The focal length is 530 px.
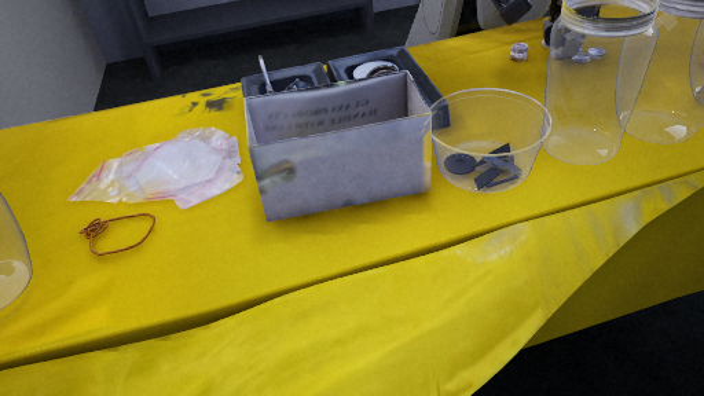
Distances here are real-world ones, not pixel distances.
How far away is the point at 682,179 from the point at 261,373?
1.619 feet

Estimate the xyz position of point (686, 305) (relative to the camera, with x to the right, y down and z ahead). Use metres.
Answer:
(0.860, 0.277, 1.354)

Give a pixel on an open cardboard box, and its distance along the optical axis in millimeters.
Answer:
(308, 172), 550 millimeters

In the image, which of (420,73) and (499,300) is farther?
(420,73)

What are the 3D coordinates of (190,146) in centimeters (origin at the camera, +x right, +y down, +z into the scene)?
(-21.0, -6.7, 68.5)

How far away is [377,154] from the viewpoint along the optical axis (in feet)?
1.806

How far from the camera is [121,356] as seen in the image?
0.493 meters

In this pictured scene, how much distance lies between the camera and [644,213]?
0.565 meters

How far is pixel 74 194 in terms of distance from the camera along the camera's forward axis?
2.157ft

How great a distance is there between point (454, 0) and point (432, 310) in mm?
689

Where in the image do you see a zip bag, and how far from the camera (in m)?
(219, 186), 0.639 m

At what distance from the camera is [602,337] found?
130.9 cm

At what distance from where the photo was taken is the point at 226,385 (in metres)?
0.475

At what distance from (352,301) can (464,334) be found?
0.112 m

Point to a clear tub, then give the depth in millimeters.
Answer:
[480,113], 647 millimeters

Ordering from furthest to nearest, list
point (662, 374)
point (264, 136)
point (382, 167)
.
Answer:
1. point (662, 374)
2. point (264, 136)
3. point (382, 167)

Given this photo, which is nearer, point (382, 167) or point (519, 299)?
point (519, 299)

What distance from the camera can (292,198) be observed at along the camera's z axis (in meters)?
0.570

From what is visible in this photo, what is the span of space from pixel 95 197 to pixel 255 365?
321mm

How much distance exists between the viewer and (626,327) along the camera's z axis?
132.3 cm
